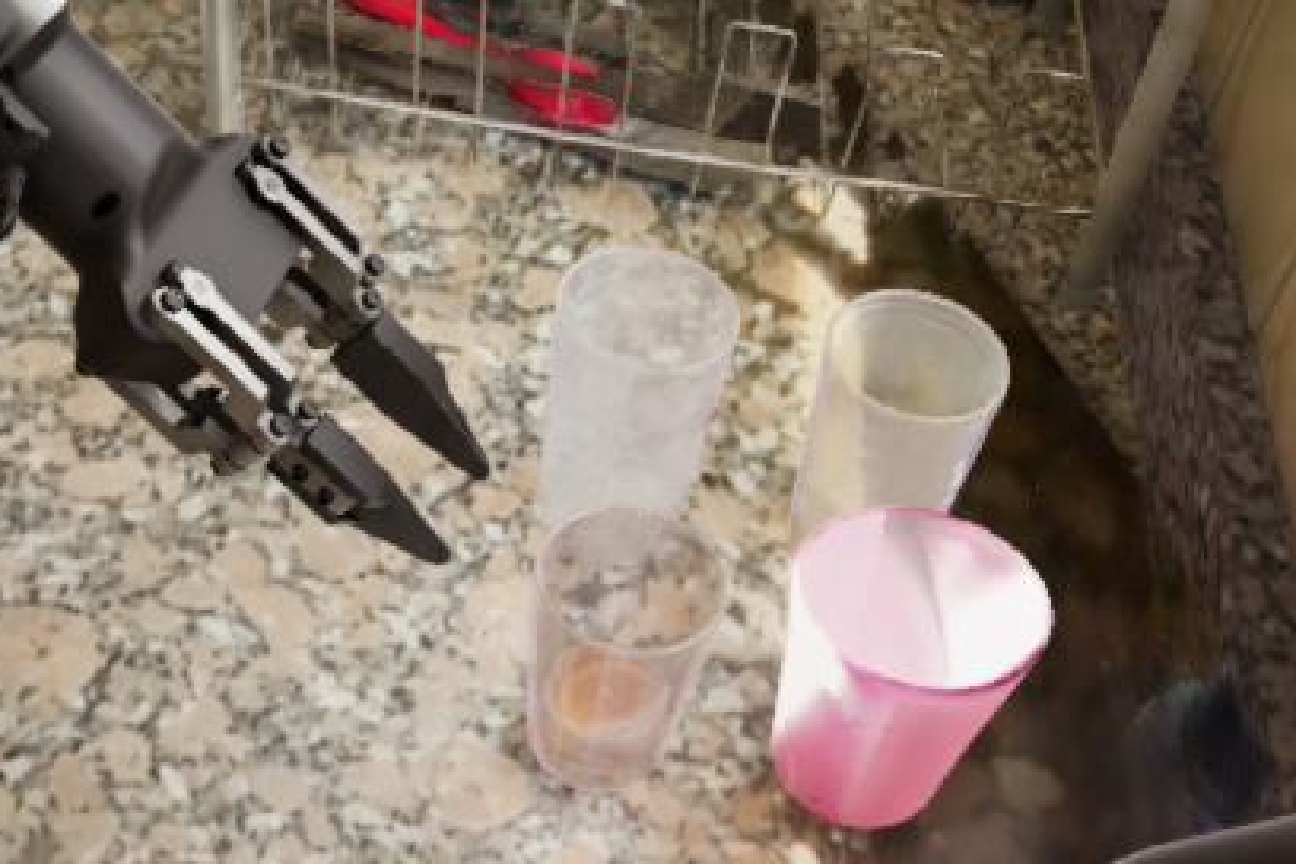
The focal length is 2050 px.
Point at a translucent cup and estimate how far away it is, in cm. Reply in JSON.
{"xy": [894, 446], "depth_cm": 73.5}
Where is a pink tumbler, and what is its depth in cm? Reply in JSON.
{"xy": [916, 659], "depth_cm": 75.7}
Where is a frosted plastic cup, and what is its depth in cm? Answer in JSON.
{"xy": [633, 328], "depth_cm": 78.2}
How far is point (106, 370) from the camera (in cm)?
55.5
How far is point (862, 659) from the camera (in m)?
0.765
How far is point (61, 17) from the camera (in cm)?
54.1
